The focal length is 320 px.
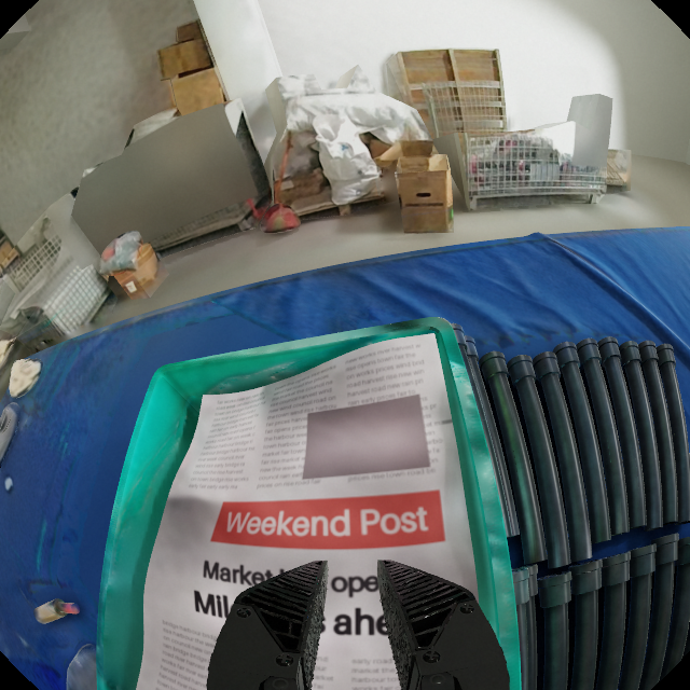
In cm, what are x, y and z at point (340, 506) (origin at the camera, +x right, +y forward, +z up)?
(-0.3, 18.4, -10.2)

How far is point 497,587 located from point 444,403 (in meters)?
0.130

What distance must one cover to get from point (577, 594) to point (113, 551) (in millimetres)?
417

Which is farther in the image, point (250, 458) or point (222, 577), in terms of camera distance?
point (250, 458)

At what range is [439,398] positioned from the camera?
0.221 meters

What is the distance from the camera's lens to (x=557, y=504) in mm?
236

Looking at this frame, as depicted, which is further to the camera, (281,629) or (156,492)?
(156,492)

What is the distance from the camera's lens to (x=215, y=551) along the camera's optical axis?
0.577 ft

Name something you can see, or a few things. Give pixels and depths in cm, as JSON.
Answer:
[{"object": "capped tube", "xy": [613, 445], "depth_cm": 24.8}]

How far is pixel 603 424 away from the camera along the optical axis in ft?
0.890

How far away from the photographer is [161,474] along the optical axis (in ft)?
0.859

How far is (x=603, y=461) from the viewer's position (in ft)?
0.842

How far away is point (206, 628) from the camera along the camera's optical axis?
143 millimetres

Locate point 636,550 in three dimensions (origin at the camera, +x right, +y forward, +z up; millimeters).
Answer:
(287, 169, -202)

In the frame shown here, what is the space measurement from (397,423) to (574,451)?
0.217 m

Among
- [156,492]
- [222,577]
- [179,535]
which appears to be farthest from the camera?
[156,492]

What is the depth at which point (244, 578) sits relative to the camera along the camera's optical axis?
161mm

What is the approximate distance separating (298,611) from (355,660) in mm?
106
